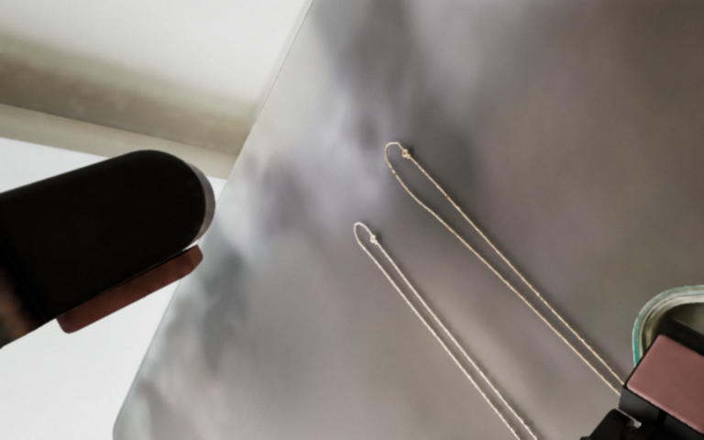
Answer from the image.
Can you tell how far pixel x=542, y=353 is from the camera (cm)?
Around 33.5 cm
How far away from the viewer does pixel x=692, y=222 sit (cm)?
Around 28.7 cm
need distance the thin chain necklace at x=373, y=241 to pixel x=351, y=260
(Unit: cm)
Around 2.7 cm
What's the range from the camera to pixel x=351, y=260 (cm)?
Around 45.6 cm
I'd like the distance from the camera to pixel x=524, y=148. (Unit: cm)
Around 35.9 cm
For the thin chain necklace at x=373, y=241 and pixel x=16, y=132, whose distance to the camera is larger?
Pixel x=16, y=132
